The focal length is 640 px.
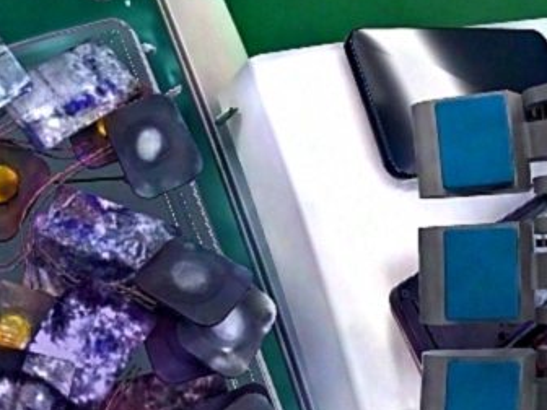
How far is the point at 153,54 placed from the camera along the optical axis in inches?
13.45

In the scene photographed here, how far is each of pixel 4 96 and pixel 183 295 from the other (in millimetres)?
128

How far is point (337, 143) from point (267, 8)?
0.415 feet

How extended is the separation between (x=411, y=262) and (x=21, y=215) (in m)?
0.19

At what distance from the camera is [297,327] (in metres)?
0.32

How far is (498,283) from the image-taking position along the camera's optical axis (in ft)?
0.48

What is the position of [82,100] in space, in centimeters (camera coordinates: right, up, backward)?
(-9.3, 5.2, -30.4)

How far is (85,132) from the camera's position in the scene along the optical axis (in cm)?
30.9

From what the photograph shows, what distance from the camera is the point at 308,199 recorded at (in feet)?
0.97

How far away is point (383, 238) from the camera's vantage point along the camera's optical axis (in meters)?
0.30

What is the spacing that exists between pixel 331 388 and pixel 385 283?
56 millimetres

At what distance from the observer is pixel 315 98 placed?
1.023 feet

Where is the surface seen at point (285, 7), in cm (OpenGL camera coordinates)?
(1.0, 12.4, -39.5)

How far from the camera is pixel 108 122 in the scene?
304 mm

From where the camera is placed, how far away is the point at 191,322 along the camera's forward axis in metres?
0.28

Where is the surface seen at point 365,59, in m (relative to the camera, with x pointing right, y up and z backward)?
(0.048, 0.073, -0.320)

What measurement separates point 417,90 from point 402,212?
6.5cm
